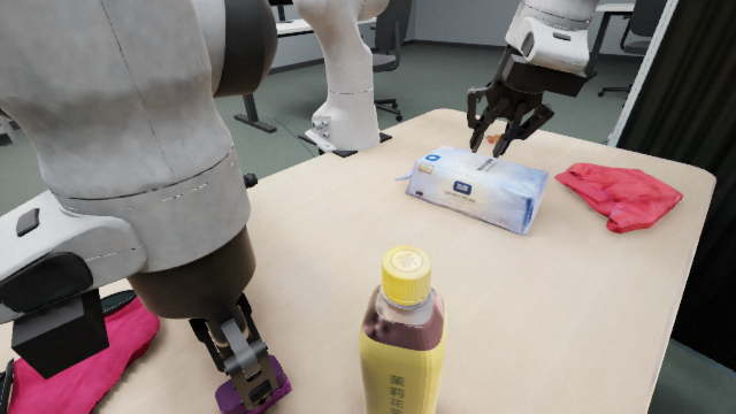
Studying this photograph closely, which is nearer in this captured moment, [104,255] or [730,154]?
[104,255]

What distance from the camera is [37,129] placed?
0.425ft

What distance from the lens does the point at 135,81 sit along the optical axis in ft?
0.416

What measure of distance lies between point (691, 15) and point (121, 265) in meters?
1.003

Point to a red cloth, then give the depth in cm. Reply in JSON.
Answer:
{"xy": [626, 206], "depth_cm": 53.7}

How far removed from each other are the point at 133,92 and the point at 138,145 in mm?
23

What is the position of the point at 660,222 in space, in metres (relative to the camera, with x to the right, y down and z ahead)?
(0.489, 0.026, 0.542)

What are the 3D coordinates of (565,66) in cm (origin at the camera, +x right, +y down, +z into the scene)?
(22.6, -16.1, 37.1)

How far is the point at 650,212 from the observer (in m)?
0.527

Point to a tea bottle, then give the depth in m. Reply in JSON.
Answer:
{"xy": [411, 363], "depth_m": 0.199}

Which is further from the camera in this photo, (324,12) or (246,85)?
(324,12)

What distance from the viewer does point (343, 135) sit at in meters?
0.796

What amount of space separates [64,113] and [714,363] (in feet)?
4.380

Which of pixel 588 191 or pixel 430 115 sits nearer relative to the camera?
pixel 588 191

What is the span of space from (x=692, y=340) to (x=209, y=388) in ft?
3.821

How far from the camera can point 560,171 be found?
0.697 meters

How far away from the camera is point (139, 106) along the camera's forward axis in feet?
0.436

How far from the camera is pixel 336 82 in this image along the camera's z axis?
742 millimetres

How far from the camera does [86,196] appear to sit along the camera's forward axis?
0.142 meters
